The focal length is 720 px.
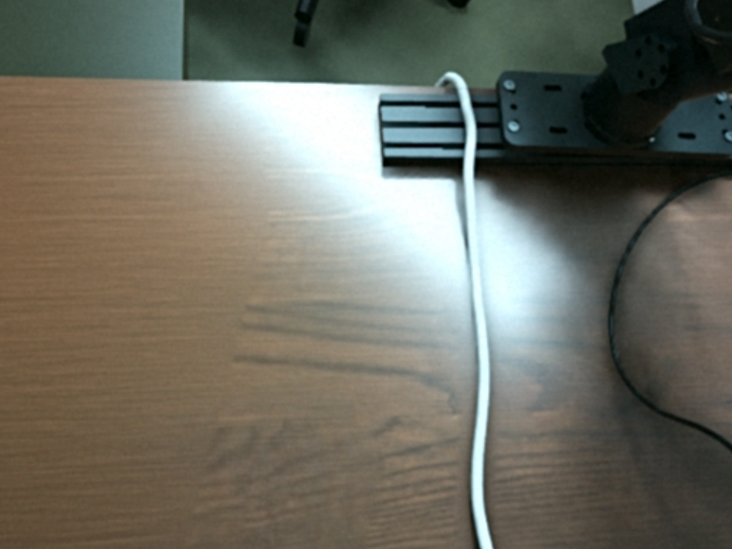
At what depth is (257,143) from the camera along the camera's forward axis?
0.601 meters

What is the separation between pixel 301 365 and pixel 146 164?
20.9cm

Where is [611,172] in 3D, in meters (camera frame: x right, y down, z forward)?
(0.212, -0.088, 0.630)

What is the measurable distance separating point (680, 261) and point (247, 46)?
1.153 metres

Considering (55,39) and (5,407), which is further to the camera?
(55,39)

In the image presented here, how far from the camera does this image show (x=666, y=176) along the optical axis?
635 mm

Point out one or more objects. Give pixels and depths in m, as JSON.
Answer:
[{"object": "white power strip cord", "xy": [457, 82], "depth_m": 0.617}]

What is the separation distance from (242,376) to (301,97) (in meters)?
0.249

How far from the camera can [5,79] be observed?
0.596 m

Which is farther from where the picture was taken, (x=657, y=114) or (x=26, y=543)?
(x=657, y=114)

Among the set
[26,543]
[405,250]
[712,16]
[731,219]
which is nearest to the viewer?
[712,16]

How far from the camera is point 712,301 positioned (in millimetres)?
596

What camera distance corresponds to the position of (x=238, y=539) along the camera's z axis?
1.598 feet

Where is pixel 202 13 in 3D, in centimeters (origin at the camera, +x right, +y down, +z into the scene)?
(-34.9, -55.5, 154.5)

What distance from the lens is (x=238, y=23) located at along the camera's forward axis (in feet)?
5.072

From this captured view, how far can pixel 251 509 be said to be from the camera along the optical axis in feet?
1.625

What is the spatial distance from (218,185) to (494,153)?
22.9 centimetres

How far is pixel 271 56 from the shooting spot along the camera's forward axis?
1525mm
